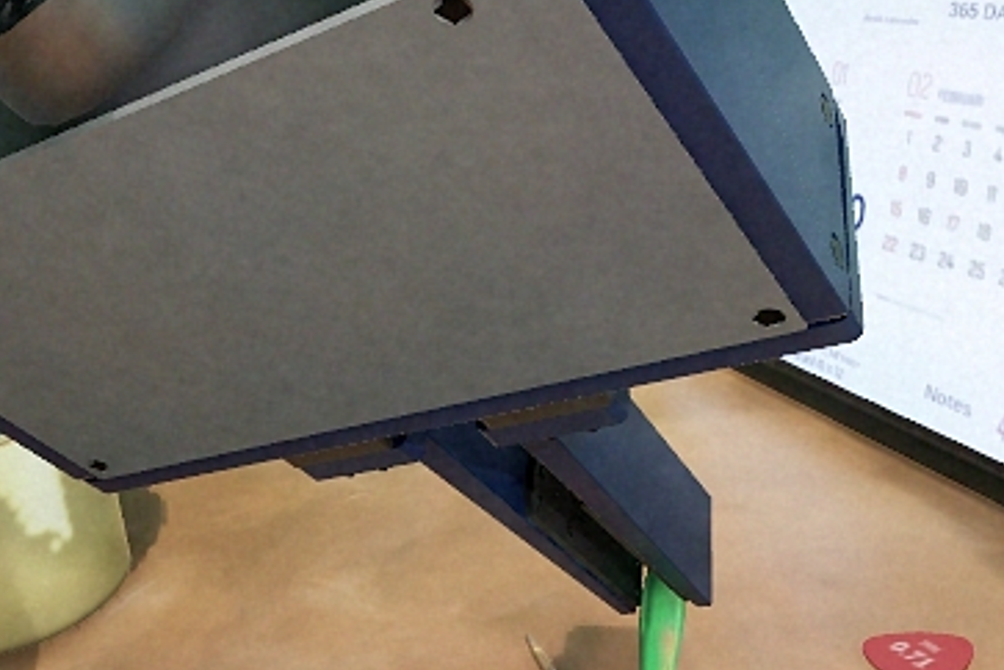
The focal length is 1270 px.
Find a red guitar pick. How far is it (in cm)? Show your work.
Position in the image: (933, 668)
Opposite edges: (868, 660), (970, 660)
Size in pixels = 970 - 868 = 102 px
True size: about 2.8 cm
Depth = focal length * true size / size in pixels = 1270 * 2.8 / 102 = 34.9 cm
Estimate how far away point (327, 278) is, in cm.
18.4
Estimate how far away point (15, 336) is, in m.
0.211
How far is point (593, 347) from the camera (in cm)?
18.9
